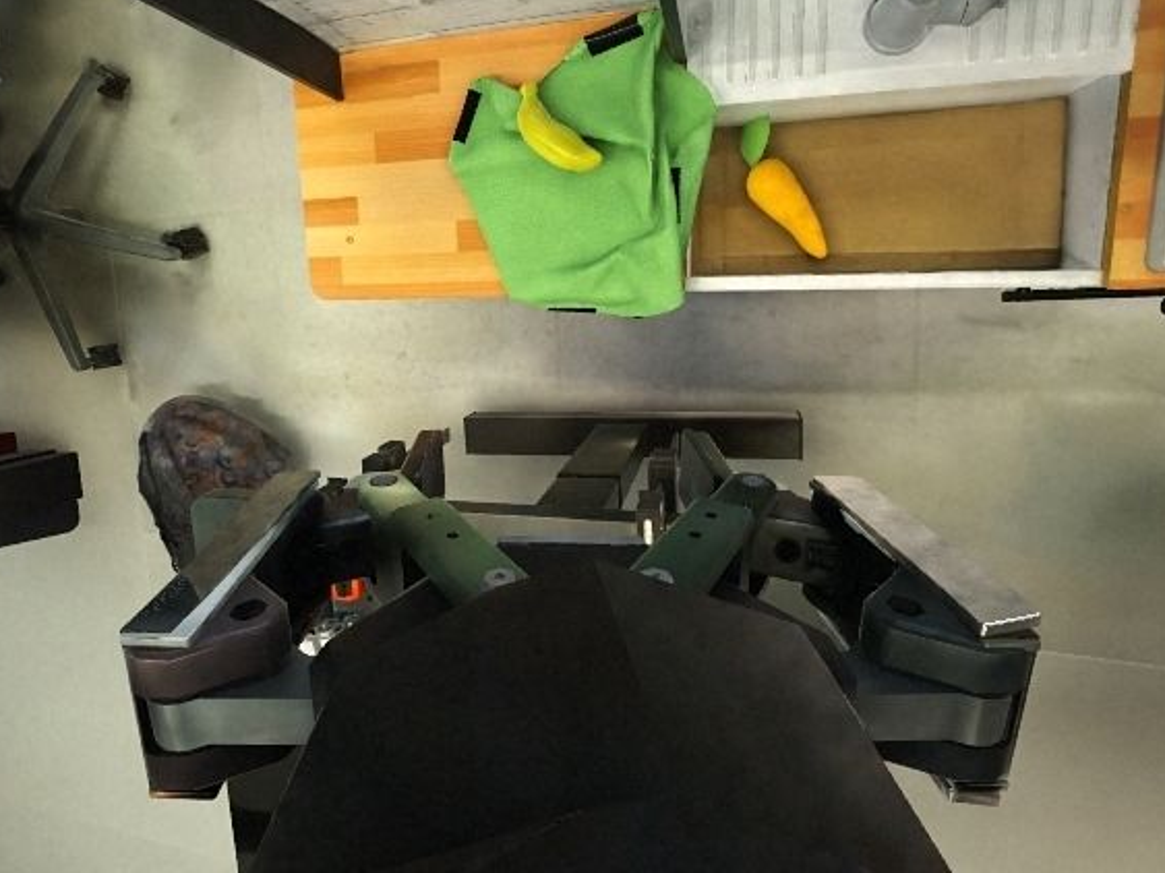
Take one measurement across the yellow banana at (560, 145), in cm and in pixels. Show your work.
True size ≈ 8.1 cm
Opposite edges: (521, 102), (584, 171)
Apparent size = √((584 − 521)² + (171 − 102)²) = 93 px
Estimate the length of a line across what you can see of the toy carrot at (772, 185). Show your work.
True size ≈ 13.6 cm
Opposite edges: (744, 124), (802, 248)
Apparent size = √((802 − 744)² + (248 − 124)²) = 137 px
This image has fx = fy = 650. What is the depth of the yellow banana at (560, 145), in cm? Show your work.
Depth = focal length × true size ÷ apparent size = 650 × 8.1 ÷ 93 = 56.6 cm
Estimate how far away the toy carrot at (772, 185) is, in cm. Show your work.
Depth = focal length × true size ÷ apparent size = 650 × 13.6 ÷ 137 = 64.5 cm
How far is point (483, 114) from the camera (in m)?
0.62
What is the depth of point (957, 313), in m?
1.04
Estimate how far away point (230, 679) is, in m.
0.10
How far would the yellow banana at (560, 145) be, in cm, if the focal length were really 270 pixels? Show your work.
Depth = focal length × true size ÷ apparent size = 270 × 8.1 ÷ 93 = 23.5 cm
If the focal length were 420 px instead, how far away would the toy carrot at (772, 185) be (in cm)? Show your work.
Depth = focal length × true size ÷ apparent size = 420 × 13.6 ÷ 137 = 41.7 cm
